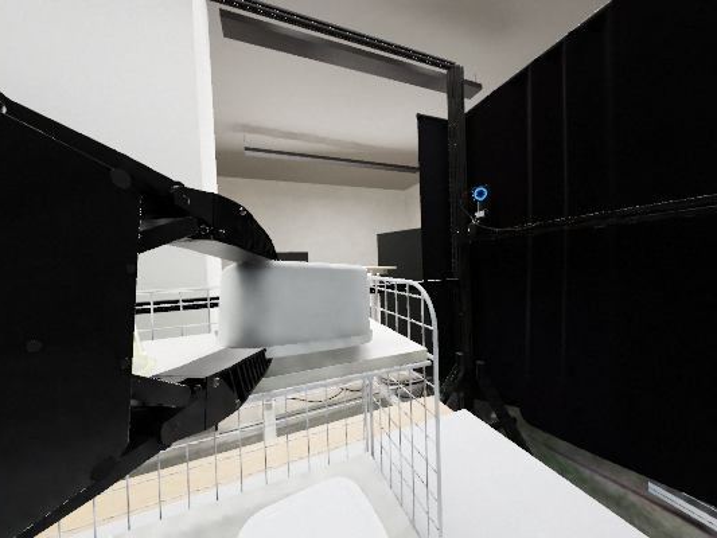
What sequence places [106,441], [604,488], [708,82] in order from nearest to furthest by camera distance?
1. [106,441]
2. [708,82]
3. [604,488]

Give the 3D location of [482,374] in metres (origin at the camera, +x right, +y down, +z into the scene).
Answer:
(0.607, 0.514, 1.228)

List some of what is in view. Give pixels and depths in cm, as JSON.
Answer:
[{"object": "white food container", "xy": [253, 314], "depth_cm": 16.5}]

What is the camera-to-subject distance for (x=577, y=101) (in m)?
0.85

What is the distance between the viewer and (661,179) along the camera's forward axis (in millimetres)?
674

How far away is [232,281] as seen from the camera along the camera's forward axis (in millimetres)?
175

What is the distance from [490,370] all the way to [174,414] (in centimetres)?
146.5

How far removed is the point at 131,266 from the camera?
73 millimetres

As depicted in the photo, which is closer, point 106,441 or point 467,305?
point 106,441

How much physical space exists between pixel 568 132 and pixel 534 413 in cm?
110.4

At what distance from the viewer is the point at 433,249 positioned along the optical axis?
1.39 m

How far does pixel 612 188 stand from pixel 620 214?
0.458ft

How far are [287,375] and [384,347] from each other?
8.3 cm

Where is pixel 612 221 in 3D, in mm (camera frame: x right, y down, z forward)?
(741, -137, 713)

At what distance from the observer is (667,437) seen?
682 millimetres

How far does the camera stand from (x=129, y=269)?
0.07 m

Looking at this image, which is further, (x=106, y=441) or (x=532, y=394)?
(x=532, y=394)

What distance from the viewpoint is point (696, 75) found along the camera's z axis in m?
0.62
